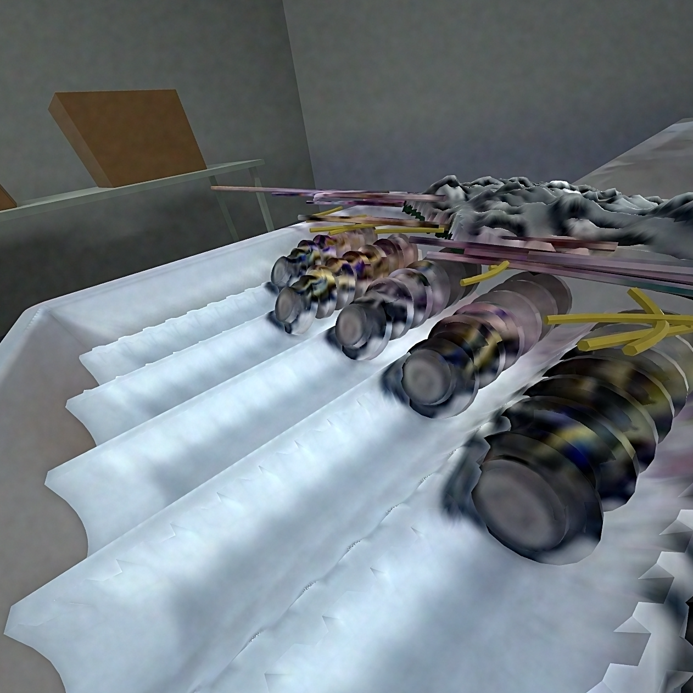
Q: Check if the dark cylinder located at column 442, row 365 is closer to camera than the surface at column 182, row 295.
A: yes
Q: Would you say the surface at column 213, row 532 lies more than 100mm from where the camera is?
A: no
Q: From the camera's point of view, is the surface at column 304, row 460 more than 100mm away?
A: no
Q: How far is the surface at column 315, row 475 from where the picture was taken, in mm?
A: roughly 69mm
Q: If I'm looking through this camera, how far away is the surface at column 549, row 365, in mm?
A: roughly 73mm
